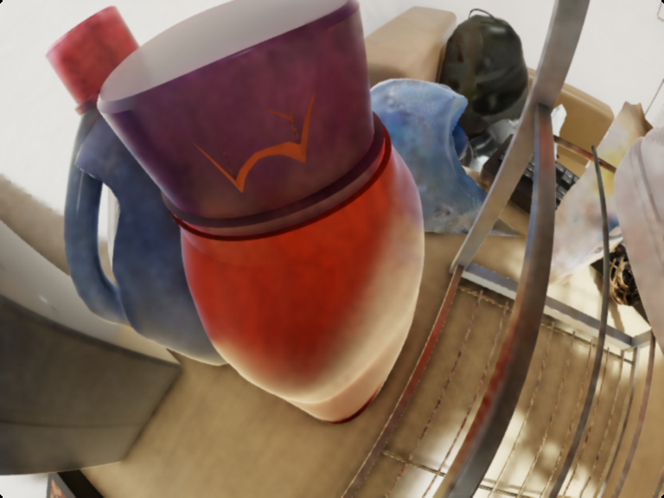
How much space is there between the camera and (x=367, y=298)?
0.10 metres

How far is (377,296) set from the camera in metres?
0.10

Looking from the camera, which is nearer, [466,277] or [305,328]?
[305,328]

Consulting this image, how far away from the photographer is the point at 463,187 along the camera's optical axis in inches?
11.50

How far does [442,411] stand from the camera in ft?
0.78

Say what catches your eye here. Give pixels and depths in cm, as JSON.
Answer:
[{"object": "red detergent bottle", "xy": [351, 288], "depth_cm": 8.8}, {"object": "metal shoe rack", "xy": [550, 72], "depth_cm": 9.2}]

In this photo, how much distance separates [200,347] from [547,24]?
1.15 metres

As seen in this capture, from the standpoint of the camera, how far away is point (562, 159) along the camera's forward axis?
73.8cm

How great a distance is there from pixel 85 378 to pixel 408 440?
0.30 meters

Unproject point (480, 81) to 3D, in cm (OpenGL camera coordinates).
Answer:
(36.6, 41.3, -55.1)

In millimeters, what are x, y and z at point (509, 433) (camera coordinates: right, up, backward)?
(185, -192, -211)

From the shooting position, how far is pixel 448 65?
55.7 centimetres

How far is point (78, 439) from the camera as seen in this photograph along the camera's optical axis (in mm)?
155

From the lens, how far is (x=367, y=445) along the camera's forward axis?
0.760 feet

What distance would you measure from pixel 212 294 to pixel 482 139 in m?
0.82

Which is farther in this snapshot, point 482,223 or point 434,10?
point 434,10

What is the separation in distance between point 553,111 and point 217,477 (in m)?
0.89
